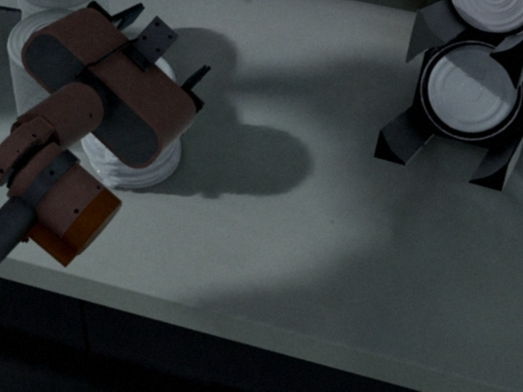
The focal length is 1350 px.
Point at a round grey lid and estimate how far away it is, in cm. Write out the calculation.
Location: (477, 82)
Edges: (447, 53), (492, 127)
Size in the image = √((492 - 447)² + (127 - 53)²) = 87 px
Real size ≈ 8.7 cm
Depth = focal length × real size / size in the image = 1350 × 8.7 / 87 = 135.0 cm
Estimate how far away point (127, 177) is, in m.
1.366
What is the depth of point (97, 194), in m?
0.988
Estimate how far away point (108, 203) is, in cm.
98.7
